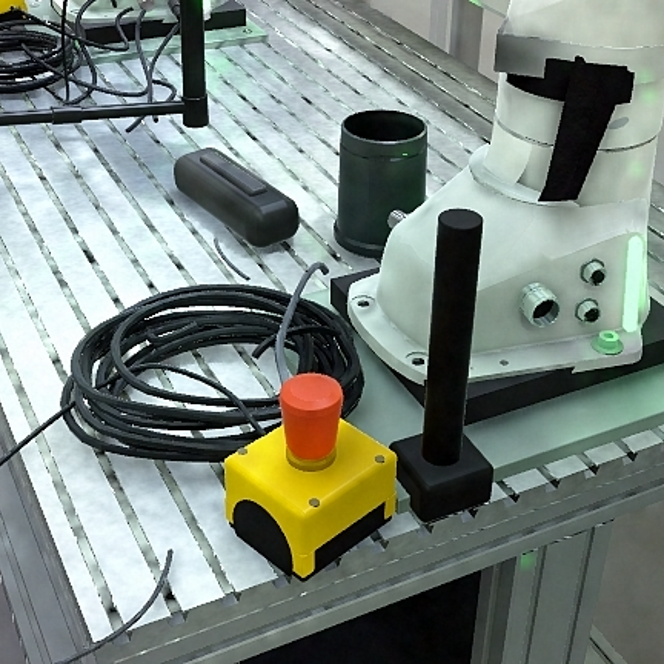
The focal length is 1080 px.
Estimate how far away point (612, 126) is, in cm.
67.4
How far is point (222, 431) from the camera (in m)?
0.714
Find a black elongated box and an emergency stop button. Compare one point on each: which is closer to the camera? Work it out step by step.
Black elongated box: pixel (234, 194), depth ≈ 91.9 cm
Emergency stop button: pixel (341, 475), depth ≈ 60.1 cm
Depths: 60.1 < 91.9
Closer to the camera: emergency stop button
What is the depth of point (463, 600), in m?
1.264
